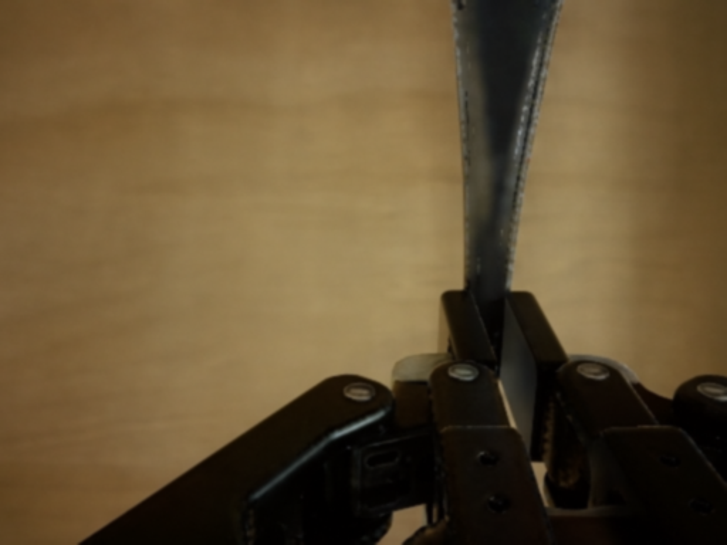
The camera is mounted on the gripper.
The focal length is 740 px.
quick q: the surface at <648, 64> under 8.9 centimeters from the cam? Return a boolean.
false
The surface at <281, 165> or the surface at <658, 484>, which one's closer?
surface at <658, 484>
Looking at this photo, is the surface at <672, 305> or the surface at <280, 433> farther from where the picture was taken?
surface at <672, 305>
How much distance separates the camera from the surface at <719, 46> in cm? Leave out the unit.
20.3
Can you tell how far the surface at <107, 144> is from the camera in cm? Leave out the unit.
21.2
